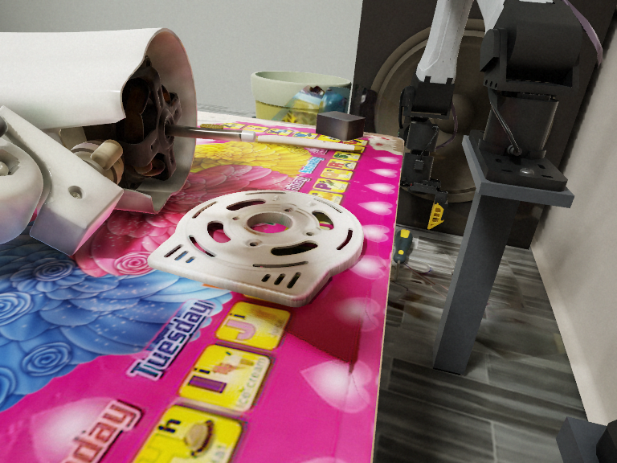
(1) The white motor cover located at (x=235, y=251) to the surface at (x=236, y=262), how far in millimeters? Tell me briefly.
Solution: Just about 11 mm.
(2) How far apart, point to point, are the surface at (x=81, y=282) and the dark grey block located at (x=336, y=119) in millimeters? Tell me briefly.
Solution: Best guess: 372 mm.
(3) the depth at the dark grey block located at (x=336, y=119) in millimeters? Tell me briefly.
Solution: 508 mm, roughly.
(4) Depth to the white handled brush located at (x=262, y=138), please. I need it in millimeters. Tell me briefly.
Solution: 463 mm or so.
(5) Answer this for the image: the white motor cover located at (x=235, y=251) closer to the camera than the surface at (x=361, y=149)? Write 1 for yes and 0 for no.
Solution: 1
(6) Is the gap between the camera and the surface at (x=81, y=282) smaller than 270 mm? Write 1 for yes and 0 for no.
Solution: 1
